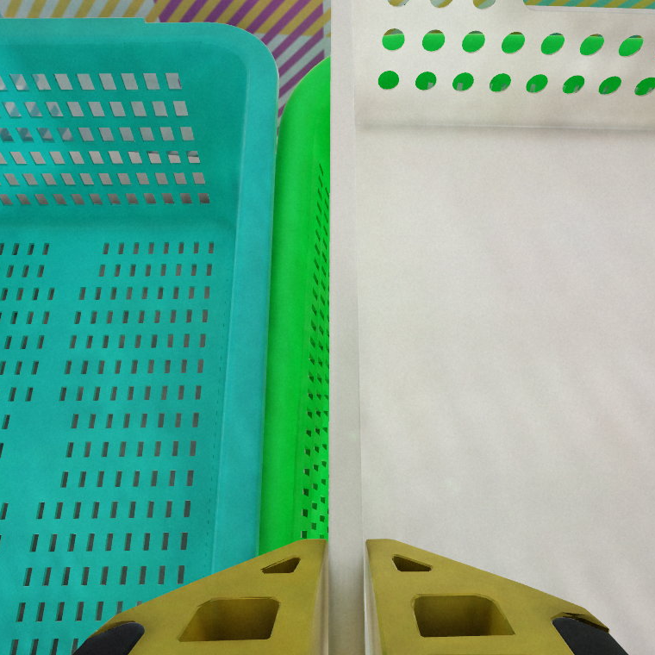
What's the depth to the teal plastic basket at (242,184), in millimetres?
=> 210 millimetres.
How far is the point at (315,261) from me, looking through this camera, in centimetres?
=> 22.5 centimetres.
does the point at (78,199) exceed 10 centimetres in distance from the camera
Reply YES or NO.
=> YES.
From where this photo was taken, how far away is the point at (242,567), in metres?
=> 0.075 metres.
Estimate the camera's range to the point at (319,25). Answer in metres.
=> 0.285 metres.
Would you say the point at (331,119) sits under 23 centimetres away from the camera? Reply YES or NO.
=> YES.
